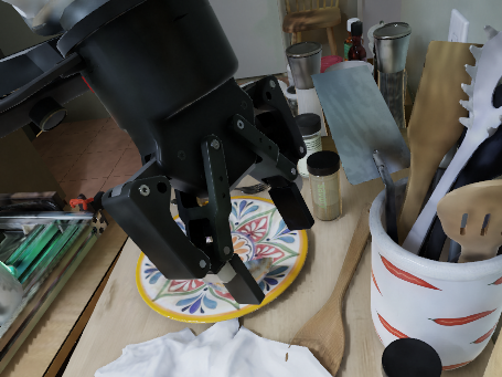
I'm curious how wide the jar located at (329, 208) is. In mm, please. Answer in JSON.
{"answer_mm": 46}
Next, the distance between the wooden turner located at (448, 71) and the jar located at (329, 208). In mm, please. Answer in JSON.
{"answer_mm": 297}
